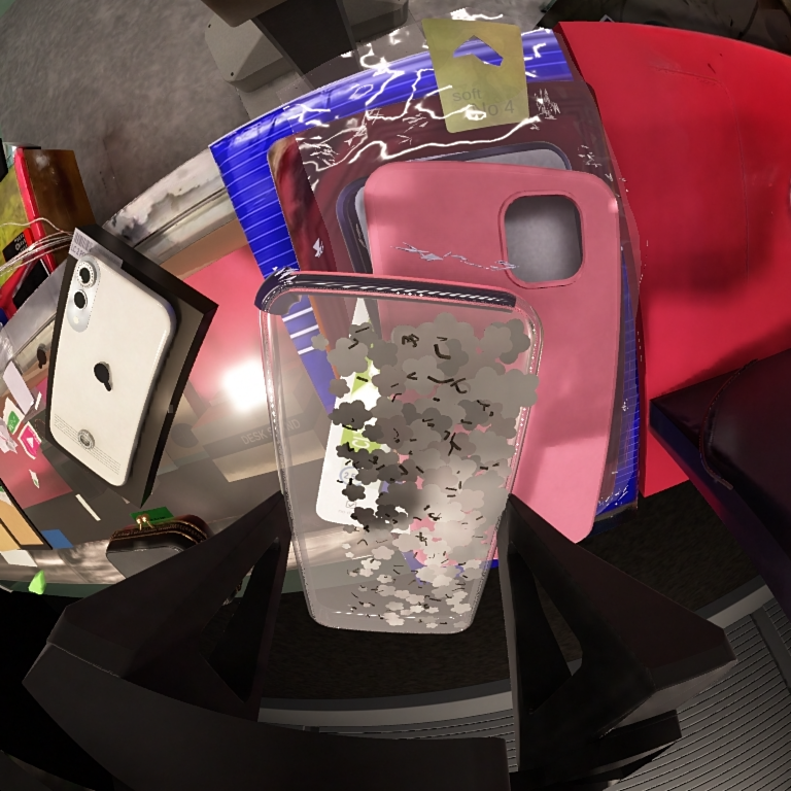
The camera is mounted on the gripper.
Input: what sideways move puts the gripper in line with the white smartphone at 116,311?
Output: 5.7 inches to the left
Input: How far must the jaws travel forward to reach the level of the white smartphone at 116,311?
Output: 2.8 inches
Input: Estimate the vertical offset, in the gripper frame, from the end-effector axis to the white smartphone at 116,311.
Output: 1.9 inches up
